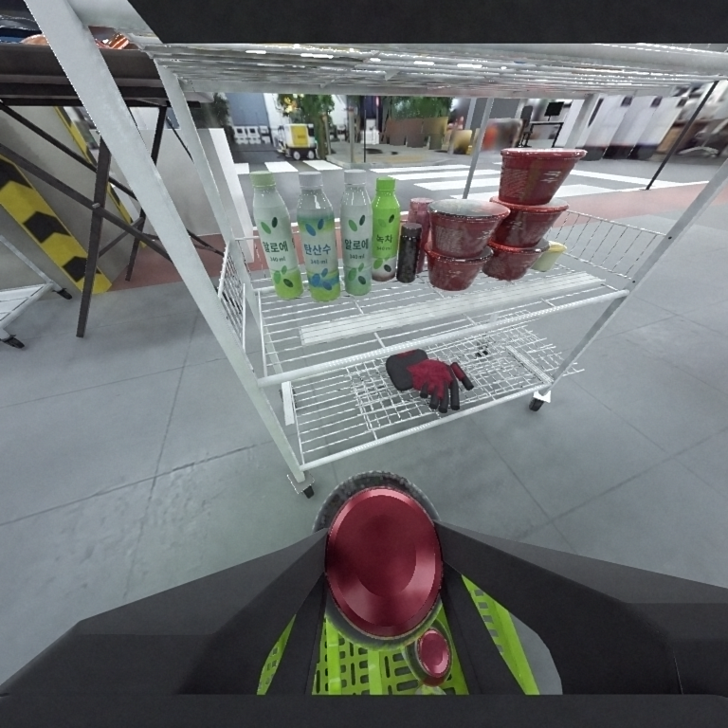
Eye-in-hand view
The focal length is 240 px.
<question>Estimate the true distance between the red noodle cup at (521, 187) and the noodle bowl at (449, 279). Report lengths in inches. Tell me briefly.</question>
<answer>Looks like 6.4 in.</answer>
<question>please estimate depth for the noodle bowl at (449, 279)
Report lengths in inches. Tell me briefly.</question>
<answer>Estimated at 16.9 in.</answer>
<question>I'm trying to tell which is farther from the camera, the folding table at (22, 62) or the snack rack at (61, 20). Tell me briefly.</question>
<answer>Looks like the folding table.</answer>
